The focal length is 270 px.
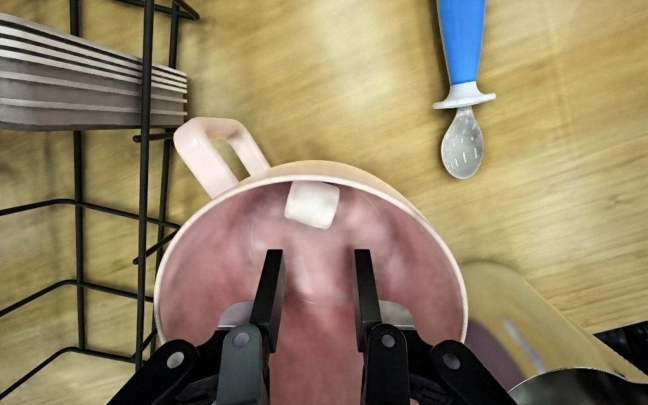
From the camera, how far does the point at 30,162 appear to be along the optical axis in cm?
18.7

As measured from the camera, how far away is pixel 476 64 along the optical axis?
0.475 feet

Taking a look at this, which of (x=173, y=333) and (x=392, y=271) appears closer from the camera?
(x=173, y=333)

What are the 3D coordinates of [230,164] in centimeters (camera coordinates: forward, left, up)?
(18.2, 6.4, 2.6)

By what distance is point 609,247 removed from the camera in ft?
0.614

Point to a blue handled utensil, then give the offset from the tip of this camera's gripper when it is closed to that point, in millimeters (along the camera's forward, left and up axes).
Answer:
(458, 47), offset (12, -74, 112)

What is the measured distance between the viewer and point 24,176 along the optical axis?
19.0 centimetres

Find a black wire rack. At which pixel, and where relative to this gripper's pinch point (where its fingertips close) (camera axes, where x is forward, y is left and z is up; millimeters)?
[144,119], offset (-8, 79, 67)

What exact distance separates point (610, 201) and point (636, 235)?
3.4cm

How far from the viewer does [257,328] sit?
0.293 ft

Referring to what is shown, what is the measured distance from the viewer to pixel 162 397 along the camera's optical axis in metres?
0.073

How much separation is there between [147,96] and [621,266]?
1.025 feet

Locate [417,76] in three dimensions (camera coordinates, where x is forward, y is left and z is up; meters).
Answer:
(0.162, -0.056, 0.076)

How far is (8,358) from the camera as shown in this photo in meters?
0.238

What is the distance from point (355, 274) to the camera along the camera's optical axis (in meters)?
0.116

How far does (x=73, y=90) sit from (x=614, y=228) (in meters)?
0.305

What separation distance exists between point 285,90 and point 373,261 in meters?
0.128

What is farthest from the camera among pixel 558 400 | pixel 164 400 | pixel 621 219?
pixel 621 219

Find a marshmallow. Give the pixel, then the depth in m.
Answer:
(313,212), 0.152 m

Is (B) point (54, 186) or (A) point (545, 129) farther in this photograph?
(B) point (54, 186)
